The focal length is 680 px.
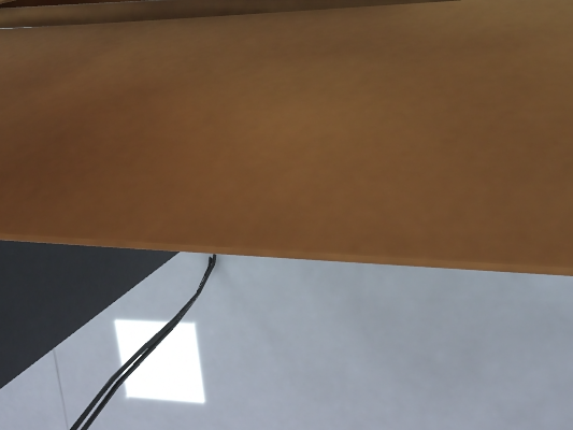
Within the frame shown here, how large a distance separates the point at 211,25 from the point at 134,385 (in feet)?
3.125

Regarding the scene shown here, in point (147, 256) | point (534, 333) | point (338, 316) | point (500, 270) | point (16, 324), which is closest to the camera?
point (500, 270)

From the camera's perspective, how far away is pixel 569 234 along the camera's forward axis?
4.98 inches

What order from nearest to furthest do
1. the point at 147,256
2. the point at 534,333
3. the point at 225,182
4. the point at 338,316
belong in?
1. the point at 225,182
2. the point at 147,256
3. the point at 534,333
4. the point at 338,316

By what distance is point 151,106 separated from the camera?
0.601ft

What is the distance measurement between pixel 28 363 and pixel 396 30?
0.328 meters

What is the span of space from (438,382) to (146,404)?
1.532 ft

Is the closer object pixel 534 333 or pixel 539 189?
pixel 539 189

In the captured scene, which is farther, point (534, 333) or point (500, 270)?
point (534, 333)

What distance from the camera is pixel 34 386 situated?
1.147m

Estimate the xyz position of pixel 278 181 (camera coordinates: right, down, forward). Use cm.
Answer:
(-0.2, -0.8, 15.2)

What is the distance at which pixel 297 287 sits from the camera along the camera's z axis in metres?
0.948

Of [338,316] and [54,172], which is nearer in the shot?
[54,172]

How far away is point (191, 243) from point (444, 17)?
0.102 meters

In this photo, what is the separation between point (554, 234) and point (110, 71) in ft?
0.449

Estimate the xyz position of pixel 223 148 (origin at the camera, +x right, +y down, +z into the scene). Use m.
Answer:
(-0.015, -0.016, 0.163)

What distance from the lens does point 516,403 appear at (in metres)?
0.905

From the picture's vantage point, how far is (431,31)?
18.7cm

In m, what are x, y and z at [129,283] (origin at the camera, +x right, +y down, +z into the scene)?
(-0.123, 0.053, 0.528)

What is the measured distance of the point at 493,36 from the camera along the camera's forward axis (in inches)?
7.05

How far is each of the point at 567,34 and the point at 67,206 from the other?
0.131 meters

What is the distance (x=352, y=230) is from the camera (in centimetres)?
13.7

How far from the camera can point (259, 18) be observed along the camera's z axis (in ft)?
0.710
